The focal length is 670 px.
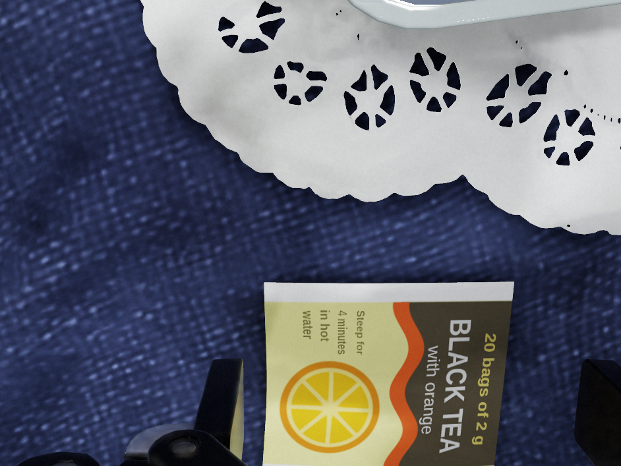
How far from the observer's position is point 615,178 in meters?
0.158

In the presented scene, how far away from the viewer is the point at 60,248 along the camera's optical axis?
160 millimetres

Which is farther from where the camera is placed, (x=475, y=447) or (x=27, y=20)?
(x=475, y=447)

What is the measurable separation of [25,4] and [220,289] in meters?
0.083

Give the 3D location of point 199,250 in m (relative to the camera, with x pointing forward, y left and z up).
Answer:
(0.171, 0.028, -0.004)

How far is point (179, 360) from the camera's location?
18.0cm

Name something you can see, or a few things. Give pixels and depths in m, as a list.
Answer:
- white doily (397, 165): 0.155 m

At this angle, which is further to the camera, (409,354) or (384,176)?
(409,354)

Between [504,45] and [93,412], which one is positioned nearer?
[504,45]

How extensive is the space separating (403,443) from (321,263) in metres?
0.055

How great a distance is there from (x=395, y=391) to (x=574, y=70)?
0.298 ft

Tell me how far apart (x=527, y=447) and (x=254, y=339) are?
83 mm

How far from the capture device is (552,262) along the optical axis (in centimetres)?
17.3

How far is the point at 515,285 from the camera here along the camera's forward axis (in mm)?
176

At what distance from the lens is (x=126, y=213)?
0.160m

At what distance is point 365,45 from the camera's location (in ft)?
0.502

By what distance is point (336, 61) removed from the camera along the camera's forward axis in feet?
0.502

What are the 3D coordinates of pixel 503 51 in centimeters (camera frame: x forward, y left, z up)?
(15.5, -4.4, 4.2)
